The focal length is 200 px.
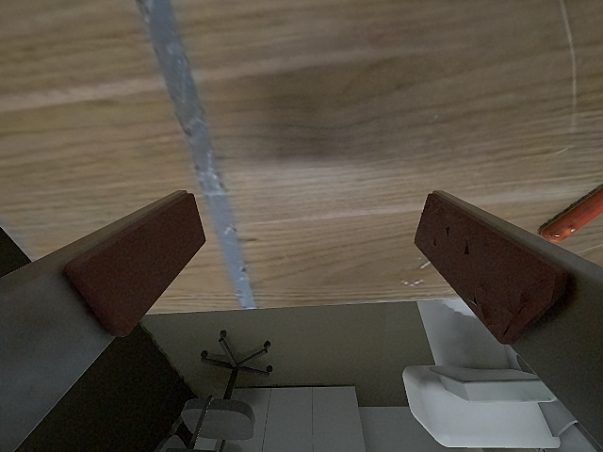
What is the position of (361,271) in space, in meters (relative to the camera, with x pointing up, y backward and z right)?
(-0.046, -0.202, 0.060)

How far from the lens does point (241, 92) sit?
13.5 cm

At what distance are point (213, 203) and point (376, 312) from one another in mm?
1580

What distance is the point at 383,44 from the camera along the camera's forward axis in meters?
0.12

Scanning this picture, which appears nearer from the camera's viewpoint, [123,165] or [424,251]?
[424,251]

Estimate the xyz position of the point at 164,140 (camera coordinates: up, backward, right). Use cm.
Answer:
(6.4, -15.1, -10.3)

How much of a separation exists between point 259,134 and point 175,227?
0.11 m

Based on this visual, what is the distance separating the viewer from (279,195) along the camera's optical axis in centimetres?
16.8

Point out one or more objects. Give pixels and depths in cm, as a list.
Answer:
- knife [557, 234]: 16.2 cm

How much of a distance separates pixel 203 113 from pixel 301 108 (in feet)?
0.23

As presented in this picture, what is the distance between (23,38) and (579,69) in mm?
345

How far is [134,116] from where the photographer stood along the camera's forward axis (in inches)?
5.68

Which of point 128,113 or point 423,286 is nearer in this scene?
point 128,113

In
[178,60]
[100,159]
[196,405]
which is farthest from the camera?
[196,405]

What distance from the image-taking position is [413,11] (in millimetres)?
114

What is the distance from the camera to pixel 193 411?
1.26m

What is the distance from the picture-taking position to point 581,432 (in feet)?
0.98

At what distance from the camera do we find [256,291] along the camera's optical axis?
22.0 cm
